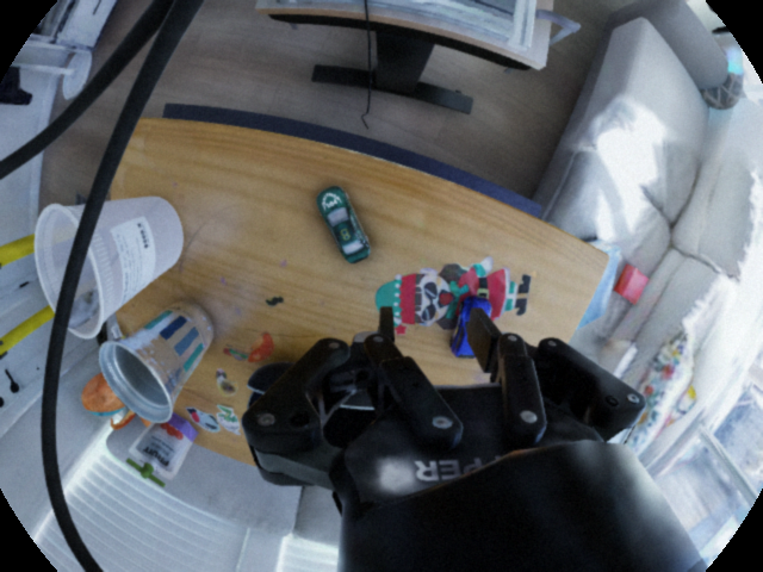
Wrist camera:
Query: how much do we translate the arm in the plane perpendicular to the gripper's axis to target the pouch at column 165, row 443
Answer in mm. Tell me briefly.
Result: I'd say 356 millimeters left and 254 millimeters down.
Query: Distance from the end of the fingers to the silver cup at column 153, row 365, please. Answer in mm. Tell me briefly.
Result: Around 228 millimeters to the silver cup at column 153, row 365.
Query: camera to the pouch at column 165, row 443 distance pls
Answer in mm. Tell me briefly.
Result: I'd estimate 321 millimeters.
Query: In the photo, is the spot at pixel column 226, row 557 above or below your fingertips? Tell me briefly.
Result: In the photo, the spot at pixel column 226, row 557 is below the fingertips.
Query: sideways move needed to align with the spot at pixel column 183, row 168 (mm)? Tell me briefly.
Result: Just about 235 millimeters left.
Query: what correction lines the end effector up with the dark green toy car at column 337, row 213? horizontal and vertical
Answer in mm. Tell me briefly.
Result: 67 millimeters left and 55 millimeters up should do it.
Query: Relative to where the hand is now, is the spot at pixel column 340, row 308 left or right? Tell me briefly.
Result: Left!
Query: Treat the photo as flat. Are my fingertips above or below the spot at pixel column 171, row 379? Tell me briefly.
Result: The fingertips appear above the spot at pixel column 171, row 379 in the photo.
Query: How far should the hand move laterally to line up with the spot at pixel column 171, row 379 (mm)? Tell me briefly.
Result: My estimate is 217 millimeters left.
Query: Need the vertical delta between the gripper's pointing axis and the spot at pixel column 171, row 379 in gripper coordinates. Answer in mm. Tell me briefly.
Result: Moving 72 millimeters down aligns it.
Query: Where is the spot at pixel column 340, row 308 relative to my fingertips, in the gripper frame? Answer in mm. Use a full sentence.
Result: It's 71 millimeters left, 42 millimeters down and 123 millimeters forward in the gripper's frame.
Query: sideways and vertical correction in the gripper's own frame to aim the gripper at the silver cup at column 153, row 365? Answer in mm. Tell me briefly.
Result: It's 222 millimeters left and 51 millimeters down.
